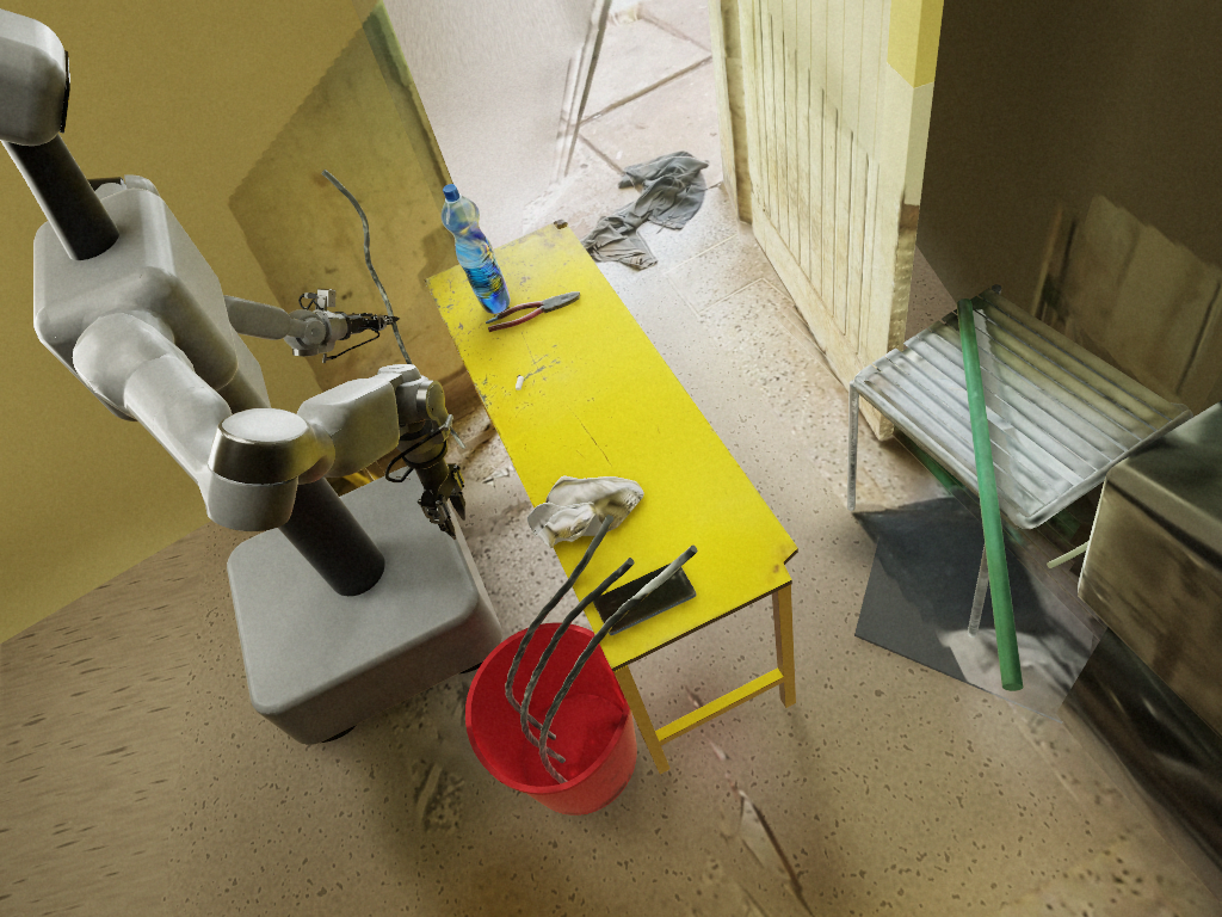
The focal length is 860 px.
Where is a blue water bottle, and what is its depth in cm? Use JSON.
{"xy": [489, 281], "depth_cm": 185.3}
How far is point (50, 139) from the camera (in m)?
1.028
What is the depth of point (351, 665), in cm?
179.3
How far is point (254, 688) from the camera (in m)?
1.802
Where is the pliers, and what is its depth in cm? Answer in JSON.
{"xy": [544, 305], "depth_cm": 190.1}
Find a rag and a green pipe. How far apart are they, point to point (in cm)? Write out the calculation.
Rag: pixel (578, 518), depth ≈ 148.8 cm
Green pipe: pixel (979, 430), depth ≈ 156.0 cm
Offset across the image ≈ 73.8 cm
Depth offset = 156.0 - 148.8 = 7.2 cm
Straight-line distance = √(offset across the image² + depth offset²) = √(73.8² + 7.2²) = 74.2 cm
